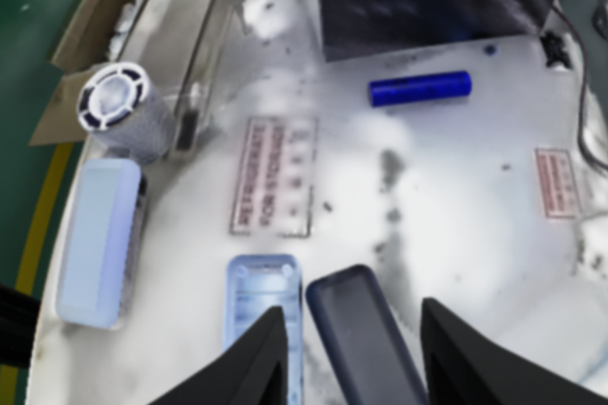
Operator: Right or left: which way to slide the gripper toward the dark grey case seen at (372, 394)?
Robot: Right, no doubt.
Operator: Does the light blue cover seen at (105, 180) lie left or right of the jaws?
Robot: Pretty sure it's left.
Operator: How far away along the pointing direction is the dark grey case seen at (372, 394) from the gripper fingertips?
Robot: Looks like 2.4 inches.
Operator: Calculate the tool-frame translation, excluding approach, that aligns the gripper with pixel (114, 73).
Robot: Aligning the claw with pixel (114, 73) in the gripper's frame takes 5.8 inches to the left and 1.6 inches up.
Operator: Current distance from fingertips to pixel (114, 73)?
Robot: Around 9.4 inches to pixel (114, 73).
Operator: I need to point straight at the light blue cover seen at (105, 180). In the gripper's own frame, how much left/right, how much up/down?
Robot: It's 5.6 inches to the left and 0.7 inches down in the gripper's frame.
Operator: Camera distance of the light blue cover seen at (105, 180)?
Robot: Somewhere near 9.6 inches.
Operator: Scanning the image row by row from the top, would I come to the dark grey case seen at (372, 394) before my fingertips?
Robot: No.
